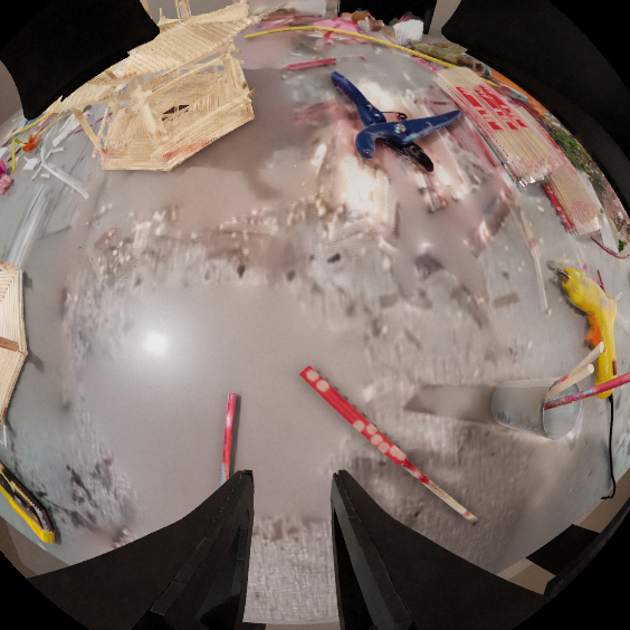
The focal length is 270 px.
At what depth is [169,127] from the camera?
20.4 centimetres

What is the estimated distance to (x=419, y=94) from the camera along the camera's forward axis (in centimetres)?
25.1

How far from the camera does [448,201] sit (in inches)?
7.87

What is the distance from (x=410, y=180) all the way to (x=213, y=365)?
0.701ft

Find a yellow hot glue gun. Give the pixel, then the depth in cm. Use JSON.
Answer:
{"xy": [597, 308], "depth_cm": 16.0}

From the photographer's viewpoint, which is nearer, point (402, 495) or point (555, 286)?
point (402, 495)

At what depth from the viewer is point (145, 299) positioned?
166mm

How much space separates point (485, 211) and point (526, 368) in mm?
141

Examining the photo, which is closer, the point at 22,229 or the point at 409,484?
the point at 409,484

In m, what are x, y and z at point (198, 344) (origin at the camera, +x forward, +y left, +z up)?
(0.160, 0.074, -0.020)

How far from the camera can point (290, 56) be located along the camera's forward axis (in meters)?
0.27

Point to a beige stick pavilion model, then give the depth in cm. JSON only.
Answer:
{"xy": [145, 121], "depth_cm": 14.3}

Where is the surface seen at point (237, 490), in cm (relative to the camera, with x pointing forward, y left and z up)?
(6.3, 2.1, -5.1)

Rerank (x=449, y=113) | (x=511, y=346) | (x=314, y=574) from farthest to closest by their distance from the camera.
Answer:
(x=449, y=113)
(x=511, y=346)
(x=314, y=574)

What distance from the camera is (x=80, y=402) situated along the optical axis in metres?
0.14

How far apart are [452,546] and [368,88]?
0.47 metres

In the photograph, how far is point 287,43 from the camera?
0.29 meters

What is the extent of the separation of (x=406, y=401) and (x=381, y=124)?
0.23 metres

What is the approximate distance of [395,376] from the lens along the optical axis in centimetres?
16.1
